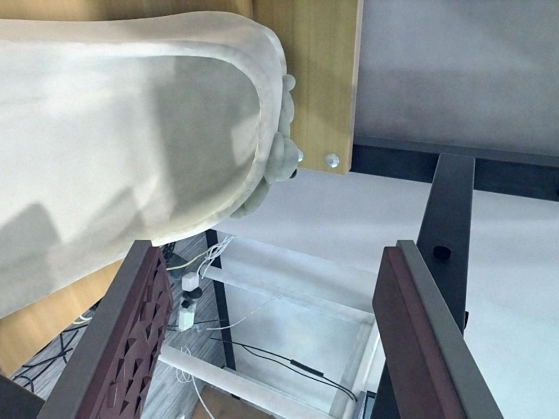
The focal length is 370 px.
Query: Find the distance between the spot at pixel x=360, y=335 and the spot at pixel x=424, y=140. [metres]
Result: Approximately 1.035 metres
Query: Report the point-to-point distance between the spot at pixel x=392, y=296 and the spot at pixel x=179, y=191. [metres]
Result: Approximately 0.144 metres
Query: Is the spot at pixel x=424, y=140 at less than 0.1 metres from the camera?
Result: Nope
Query: Tell me which of the spot at pixel x=347, y=43 and the spot at pixel x=179, y=191 sits nearer to the lens.
Result: The spot at pixel x=179, y=191
Query: Estimate the distance from the camera to the spot at pixel x=320, y=253. [metres]
Result: Approximately 0.425 metres
Query: Estimate the distance that separates the spot at pixel x=18, y=185 and the spot at pixel x=347, y=43. [metres]
Result: Approximately 0.214 metres
Query: Pick the farther one: the spot at pixel x=392, y=296 or the spot at pixel x=18, y=185.
Result: The spot at pixel x=18, y=185
